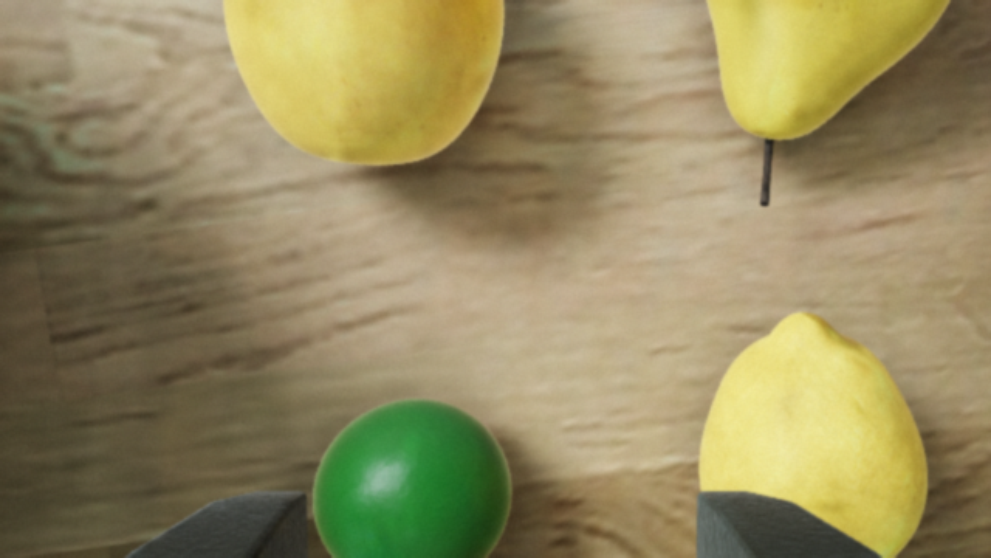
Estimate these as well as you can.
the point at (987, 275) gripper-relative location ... right 15.8 centimeters / up 3.8 centimeters / forward 13.0 centimeters
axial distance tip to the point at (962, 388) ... 13.0 centimeters
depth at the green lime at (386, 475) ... 26.5 centimeters
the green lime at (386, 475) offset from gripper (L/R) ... left 3.1 centimeters
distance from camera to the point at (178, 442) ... 31.7 centimeters
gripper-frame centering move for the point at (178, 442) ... left 10.6 centimeters / down 1.7 centimeters
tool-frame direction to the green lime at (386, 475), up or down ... down
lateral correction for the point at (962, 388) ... right
